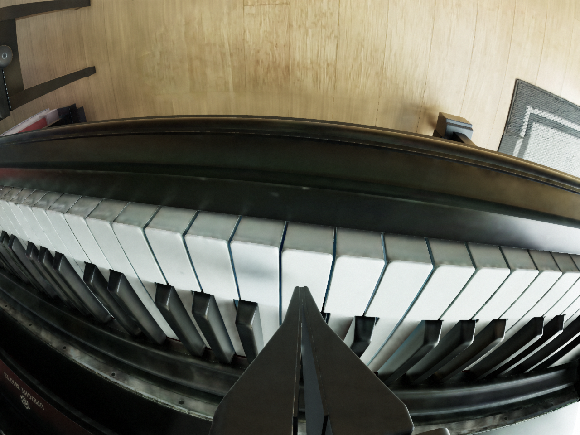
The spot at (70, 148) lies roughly 18.8 centimeters from the fingertips.
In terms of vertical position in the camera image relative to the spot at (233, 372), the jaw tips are further up.
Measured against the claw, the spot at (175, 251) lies left.
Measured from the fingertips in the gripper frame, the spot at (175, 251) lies 6.4 centimeters to the left, 1.7 centimeters up and 1.1 centimeters forward.
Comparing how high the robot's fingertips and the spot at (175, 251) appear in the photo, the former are lower.
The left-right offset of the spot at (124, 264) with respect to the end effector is 11.1 centimeters to the left.
